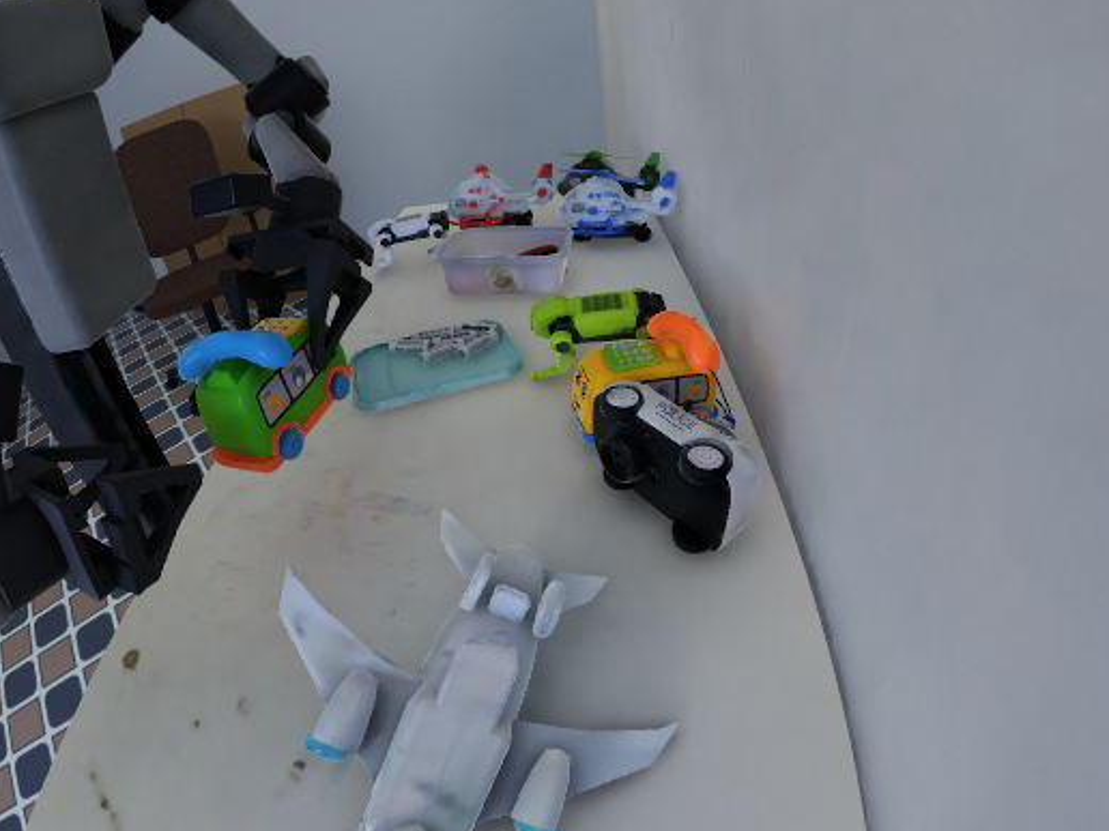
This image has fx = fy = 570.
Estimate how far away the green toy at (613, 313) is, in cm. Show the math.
True span ≈ 11.9 cm
Edge pixels: (545, 339), (661, 295)
Apparent span = √((661 - 545)² + (339 - 295)²) = 124 px
Distance = focal length · true span / apparent span = 570 · 11.9 / 124 = 54.7 cm
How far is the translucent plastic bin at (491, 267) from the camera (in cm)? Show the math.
True span ≈ 17.1 cm
Edge pixels: (434, 259), (567, 259)
Apparent span = 567 - 434 = 133 px
Distance = focal length · true span / apparent span = 570 · 17.1 / 133 = 73.3 cm
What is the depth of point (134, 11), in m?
0.462
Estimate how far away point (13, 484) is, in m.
0.257
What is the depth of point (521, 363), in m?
0.575
